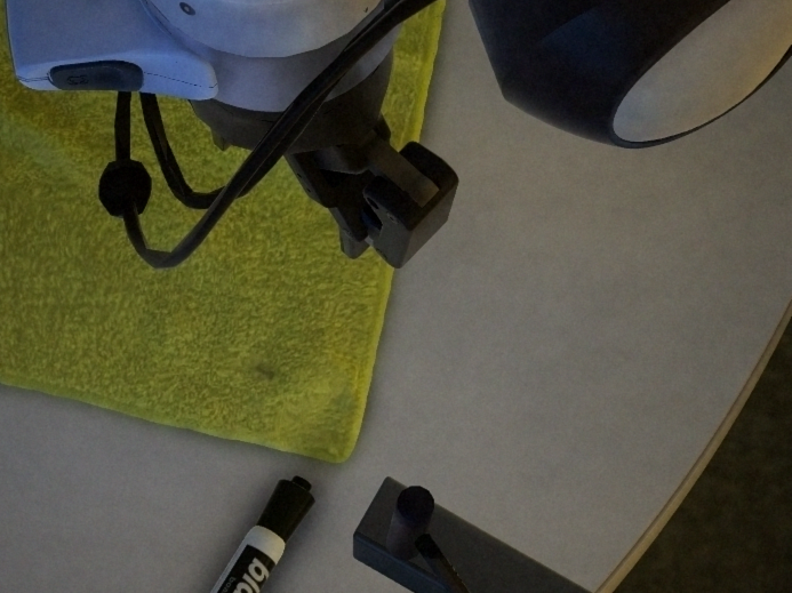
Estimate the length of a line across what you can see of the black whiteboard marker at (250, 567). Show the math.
True span ~ 1.7 cm
Edges: (233, 557), (267, 578)
Span in the image = sqrt((267 - 233)**2 + (578 - 557)**2) = 40 px
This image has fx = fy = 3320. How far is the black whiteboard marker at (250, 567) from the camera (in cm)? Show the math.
Depth = focal length * true span / span in the image = 3320 * 1.7 / 40 = 141.1 cm
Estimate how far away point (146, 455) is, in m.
1.425
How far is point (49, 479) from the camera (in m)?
1.420
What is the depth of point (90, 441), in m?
1.427
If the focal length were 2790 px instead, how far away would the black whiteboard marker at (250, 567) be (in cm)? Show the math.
Depth = focal length * true span / span in the image = 2790 * 1.7 / 40 = 118.6 cm
